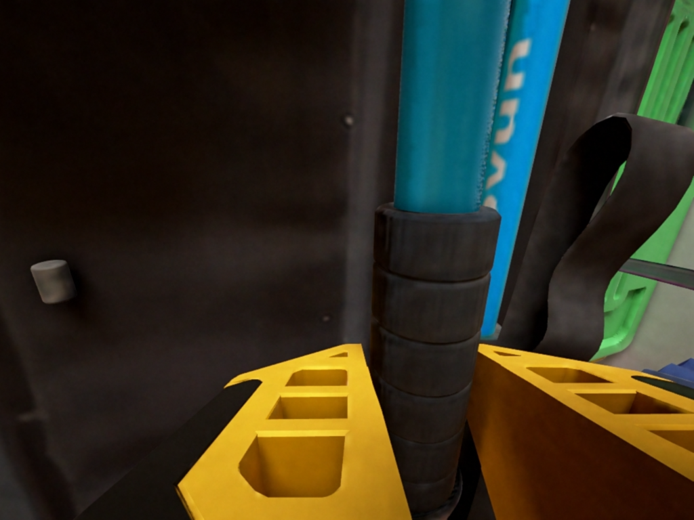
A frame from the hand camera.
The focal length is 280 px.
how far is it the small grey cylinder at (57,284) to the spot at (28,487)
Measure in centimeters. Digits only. 8.3
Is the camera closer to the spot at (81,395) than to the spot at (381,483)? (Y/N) N.
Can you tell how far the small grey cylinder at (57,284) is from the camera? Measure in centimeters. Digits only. 7.6
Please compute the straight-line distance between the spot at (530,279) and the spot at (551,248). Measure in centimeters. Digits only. 1.1
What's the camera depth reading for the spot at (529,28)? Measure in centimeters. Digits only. 9.1
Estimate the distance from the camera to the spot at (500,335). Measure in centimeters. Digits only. 8.9
